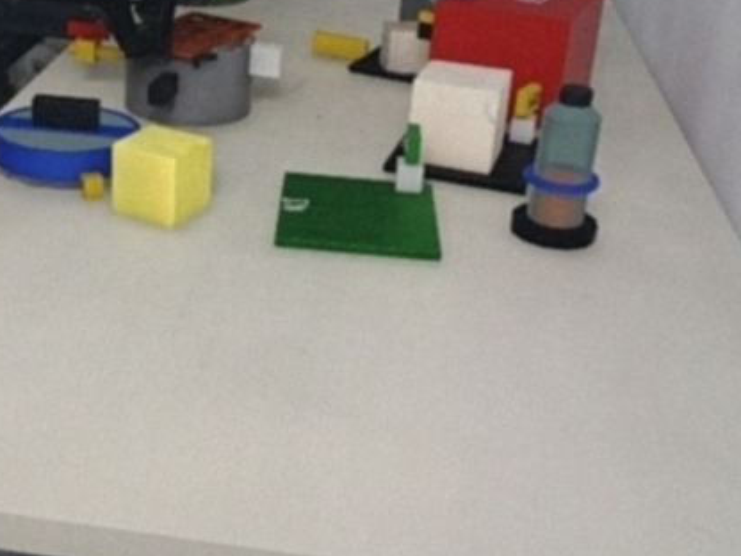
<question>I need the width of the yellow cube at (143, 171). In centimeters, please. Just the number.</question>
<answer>8.1</answer>
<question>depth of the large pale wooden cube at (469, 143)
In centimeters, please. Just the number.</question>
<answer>116.3</answer>
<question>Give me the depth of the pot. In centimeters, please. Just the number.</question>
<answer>124.5</answer>
